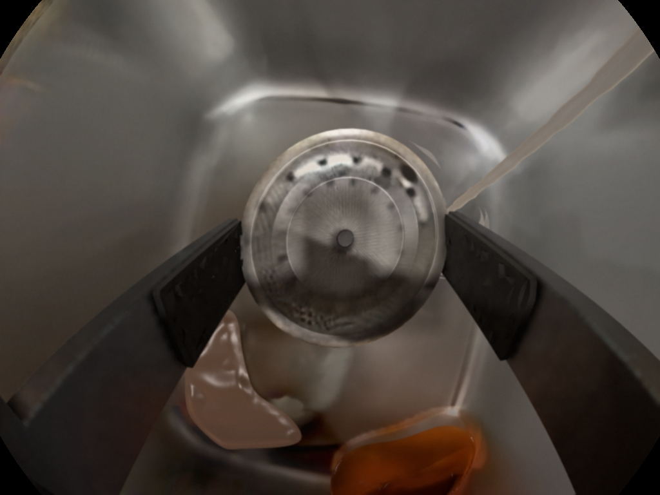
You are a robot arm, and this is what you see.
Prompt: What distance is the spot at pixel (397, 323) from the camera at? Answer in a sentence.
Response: Seen from the camera, the spot at pixel (397, 323) lies at a depth of 8.8 centimeters.

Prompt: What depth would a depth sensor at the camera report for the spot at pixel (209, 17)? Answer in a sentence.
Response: Relative to the camera, the spot at pixel (209, 17) sits at a depth of 14.3 centimeters.

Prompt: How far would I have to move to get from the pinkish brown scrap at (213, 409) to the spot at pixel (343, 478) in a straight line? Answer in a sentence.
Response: A string stretched from the pinkish brown scrap at (213, 409) to the spot at pixel (343, 478) would measure 14.9 centimeters.

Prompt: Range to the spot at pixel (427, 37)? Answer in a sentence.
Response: Relative to the camera, the spot at pixel (427, 37) sits at a depth of 15.7 centimeters.

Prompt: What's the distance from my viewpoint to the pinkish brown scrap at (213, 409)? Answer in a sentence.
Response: The pinkish brown scrap at (213, 409) sits 21.5 centimeters from the camera.

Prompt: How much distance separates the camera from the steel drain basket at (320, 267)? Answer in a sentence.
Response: The steel drain basket at (320, 267) has a depth from the camera of 9.8 centimeters.

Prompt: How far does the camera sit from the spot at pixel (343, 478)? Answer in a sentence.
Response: From where the picture was taken, the spot at pixel (343, 478) is about 18.7 centimeters away.

